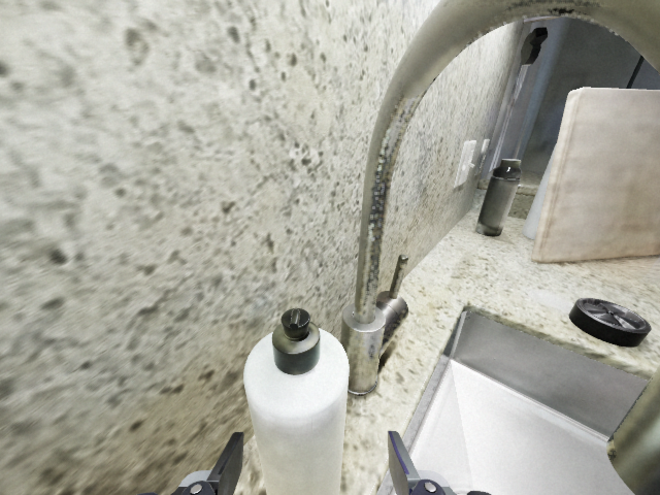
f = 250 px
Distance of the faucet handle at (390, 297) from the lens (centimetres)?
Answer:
Roughly 34.7 cm
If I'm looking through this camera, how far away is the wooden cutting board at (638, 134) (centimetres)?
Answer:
Roughly 56.6 cm
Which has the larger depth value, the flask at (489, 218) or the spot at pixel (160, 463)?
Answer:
The flask at (489, 218)
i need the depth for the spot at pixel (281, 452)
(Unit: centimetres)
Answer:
Roughly 13.4 cm
